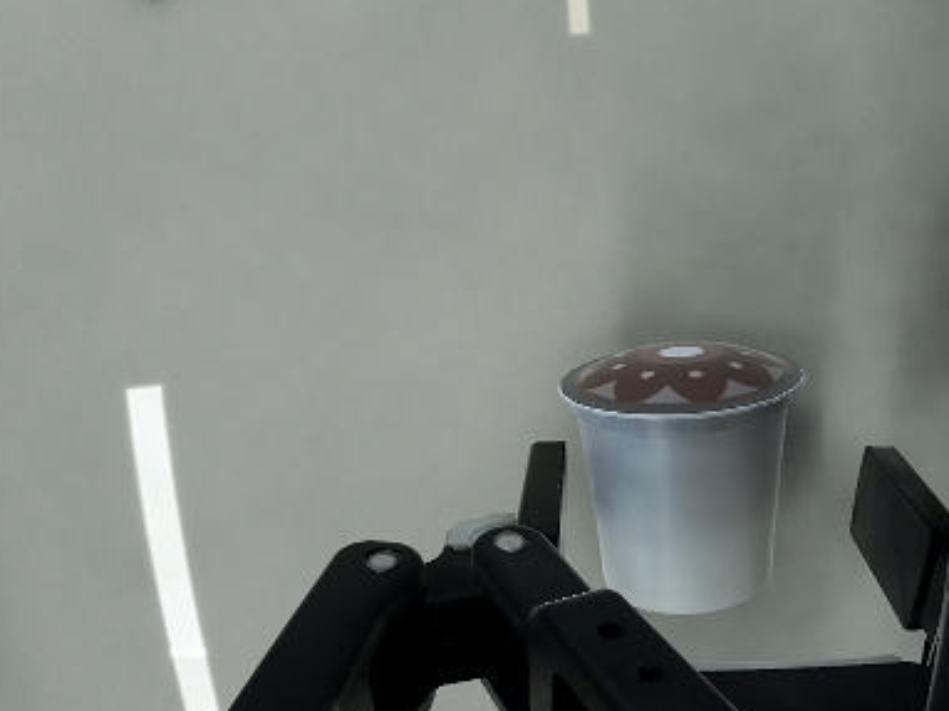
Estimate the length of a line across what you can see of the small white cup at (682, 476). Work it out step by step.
Real span ≈ 5.5 cm
Edges: (682, 342), (682, 614)
Apparent span = 614 − 342 = 272 px
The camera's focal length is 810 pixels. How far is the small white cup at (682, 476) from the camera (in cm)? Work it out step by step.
Distance from the camera = focal length × real span / apparent span = 810 × 5.5 / 272 = 16.4 cm
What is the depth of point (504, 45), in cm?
17.7
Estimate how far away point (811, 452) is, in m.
0.192
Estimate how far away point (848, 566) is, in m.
0.197
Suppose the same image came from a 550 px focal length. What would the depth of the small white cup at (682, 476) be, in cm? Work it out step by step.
Distance from the camera = focal length × real span / apparent span = 550 × 5.5 / 272 = 11.1 cm
